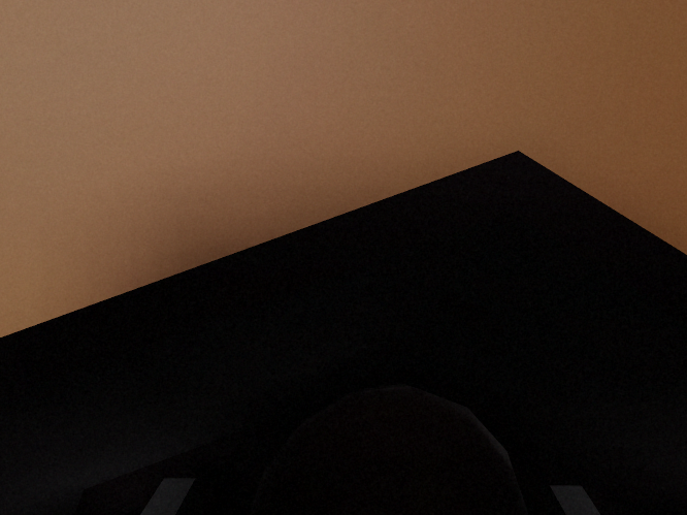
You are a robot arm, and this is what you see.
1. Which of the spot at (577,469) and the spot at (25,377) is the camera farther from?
The spot at (577,469)
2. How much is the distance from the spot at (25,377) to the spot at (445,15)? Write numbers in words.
One hundred two millimetres
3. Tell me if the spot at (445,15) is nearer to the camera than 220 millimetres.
Yes
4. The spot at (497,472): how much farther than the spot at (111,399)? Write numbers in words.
Twenty-six millimetres
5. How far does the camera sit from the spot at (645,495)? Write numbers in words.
One hundred sixty-five millimetres
